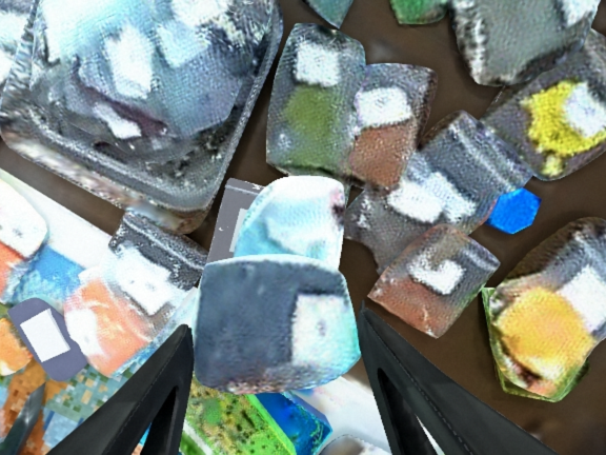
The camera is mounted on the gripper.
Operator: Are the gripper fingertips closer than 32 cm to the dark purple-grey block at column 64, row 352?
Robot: yes
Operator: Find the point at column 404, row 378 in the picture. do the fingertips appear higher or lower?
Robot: higher
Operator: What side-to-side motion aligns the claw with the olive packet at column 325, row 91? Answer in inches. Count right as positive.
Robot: 1.2
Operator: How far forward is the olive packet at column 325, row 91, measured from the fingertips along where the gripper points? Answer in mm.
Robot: 92
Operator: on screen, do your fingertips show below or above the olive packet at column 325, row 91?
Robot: below
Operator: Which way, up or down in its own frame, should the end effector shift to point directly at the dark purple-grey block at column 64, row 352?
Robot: down
